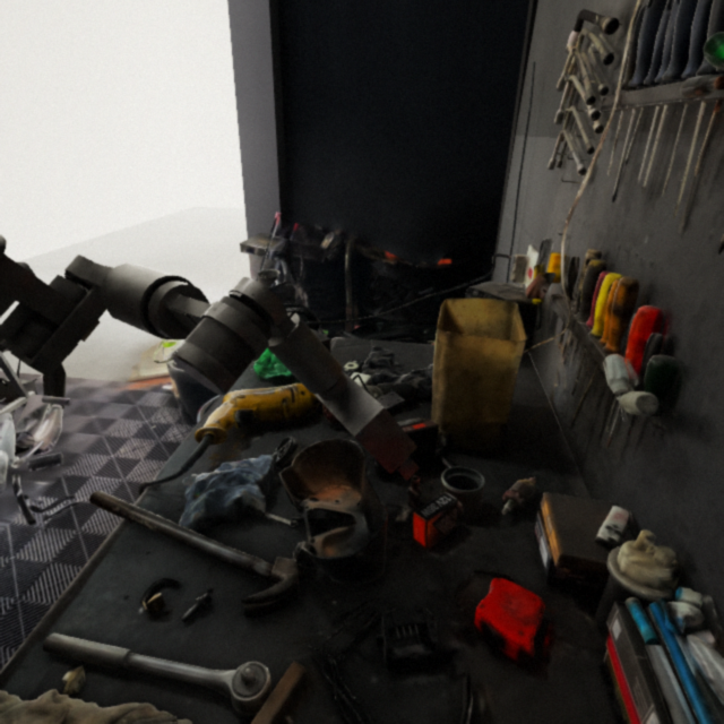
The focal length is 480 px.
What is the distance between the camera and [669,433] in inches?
20.90

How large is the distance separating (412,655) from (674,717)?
0.734 feet

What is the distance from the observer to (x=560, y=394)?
3.065ft

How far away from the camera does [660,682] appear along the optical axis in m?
0.403

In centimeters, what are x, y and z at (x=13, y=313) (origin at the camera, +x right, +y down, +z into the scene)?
(-41.4, -5.7, 57.1)

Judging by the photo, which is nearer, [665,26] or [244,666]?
[244,666]

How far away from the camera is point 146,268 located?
1.782 feet

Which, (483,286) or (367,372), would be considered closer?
(367,372)

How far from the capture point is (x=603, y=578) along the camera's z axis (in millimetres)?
568

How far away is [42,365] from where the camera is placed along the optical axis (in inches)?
22.60

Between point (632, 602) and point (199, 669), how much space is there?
0.428 m

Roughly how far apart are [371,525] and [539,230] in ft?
3.051

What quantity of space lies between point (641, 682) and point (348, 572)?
0.288 meters

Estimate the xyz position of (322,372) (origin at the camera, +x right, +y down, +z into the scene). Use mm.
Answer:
(-42, 12, 516)

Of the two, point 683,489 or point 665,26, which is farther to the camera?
point 665,26

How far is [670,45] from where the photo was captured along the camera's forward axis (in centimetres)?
56.0

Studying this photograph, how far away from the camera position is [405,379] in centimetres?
98.3
